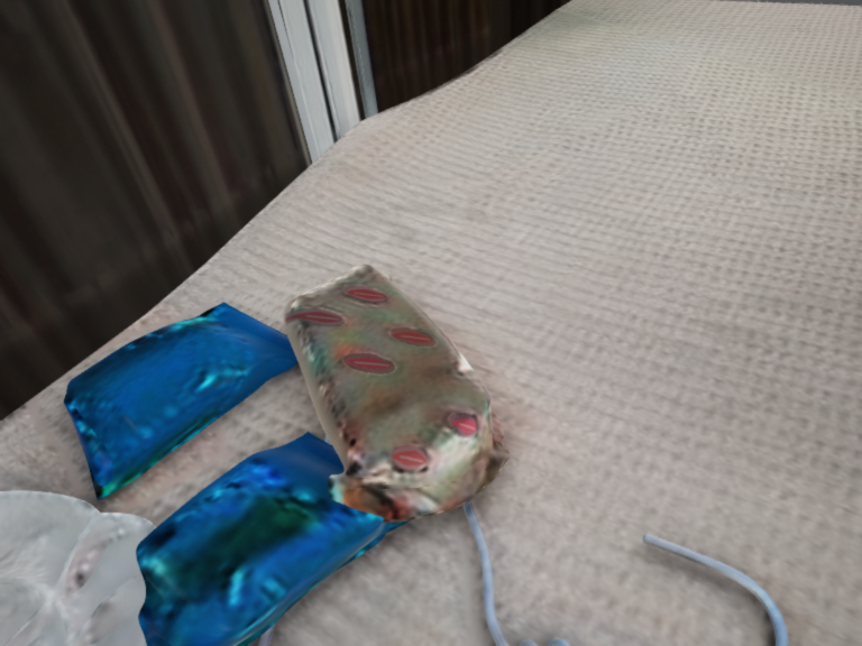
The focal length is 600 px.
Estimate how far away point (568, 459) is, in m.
0.28
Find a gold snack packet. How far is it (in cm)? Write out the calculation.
Position in the image: (438, 416)
Endpoints: (316, 412), (472, 368)
Apparent size = √((472 − 316)² + (412 − 368)²) = 162 px
Physical size ≈ 7.6 cm
Depth = focal length × physical size ÷ apparent size = 600 × 7.6 ÷ 162 = 28.1 cm
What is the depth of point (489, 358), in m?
0.34
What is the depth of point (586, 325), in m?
0.35
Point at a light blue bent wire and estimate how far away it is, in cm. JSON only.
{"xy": [704, 559], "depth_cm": 23.3}
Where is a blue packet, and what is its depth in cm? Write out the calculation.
Position in the image: (140, 423)
Endpoints: (81, 443), (263, 323)
Apparent size = √((263 − 81)² + (443 − 323)²) = 218 px
Physical size ≈ 11.4 cm
Depth = focal length × physical size ÷ apparent size = 600 × 11.4 ÷ 218 = 31.4 cm
